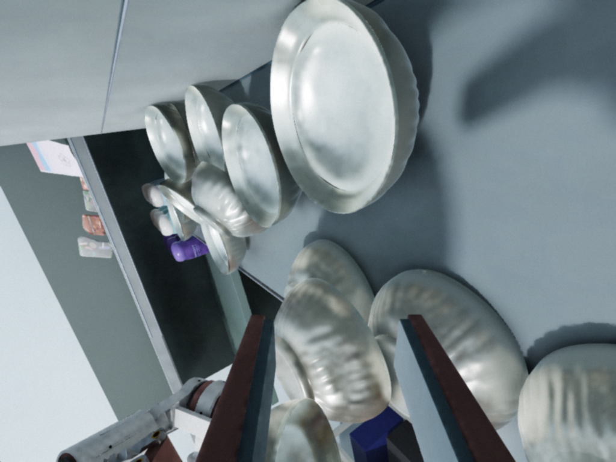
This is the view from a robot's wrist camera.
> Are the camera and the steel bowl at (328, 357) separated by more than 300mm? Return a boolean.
false
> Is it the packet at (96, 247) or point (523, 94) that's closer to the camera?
point (523, 94)
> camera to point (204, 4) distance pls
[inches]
around 6.4in
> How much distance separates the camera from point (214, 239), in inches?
around 23.0in
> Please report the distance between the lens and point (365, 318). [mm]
around 293mm
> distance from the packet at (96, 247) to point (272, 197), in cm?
around 93.2cm
